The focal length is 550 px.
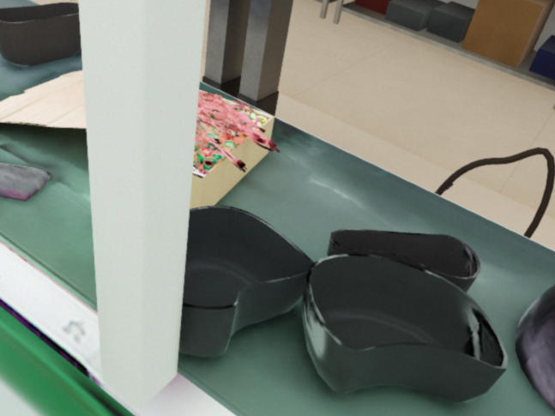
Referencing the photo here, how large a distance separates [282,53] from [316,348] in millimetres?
816

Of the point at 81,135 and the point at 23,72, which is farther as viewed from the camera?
the point at 23,72

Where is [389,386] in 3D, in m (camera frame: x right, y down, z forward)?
(0.090, 0.143, 0.436)

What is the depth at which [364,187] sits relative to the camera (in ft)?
2.17

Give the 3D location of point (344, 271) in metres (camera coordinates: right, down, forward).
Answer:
(0.057, 0.054, 0.464)

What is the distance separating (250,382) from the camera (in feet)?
1.37

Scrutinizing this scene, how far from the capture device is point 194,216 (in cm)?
47.8

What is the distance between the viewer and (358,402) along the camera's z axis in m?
0.42

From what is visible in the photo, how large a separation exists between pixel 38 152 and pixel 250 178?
23.8 centimetres

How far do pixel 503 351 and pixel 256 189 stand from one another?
317 mm

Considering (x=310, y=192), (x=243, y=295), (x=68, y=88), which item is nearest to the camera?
(x=243, y=295)

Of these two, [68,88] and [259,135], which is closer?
[259,135]

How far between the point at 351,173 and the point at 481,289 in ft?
0.71

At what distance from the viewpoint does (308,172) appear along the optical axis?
66.6 cm

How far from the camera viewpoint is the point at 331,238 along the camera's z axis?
18.61 inches

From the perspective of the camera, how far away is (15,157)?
597 mm

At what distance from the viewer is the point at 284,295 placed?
0.44m
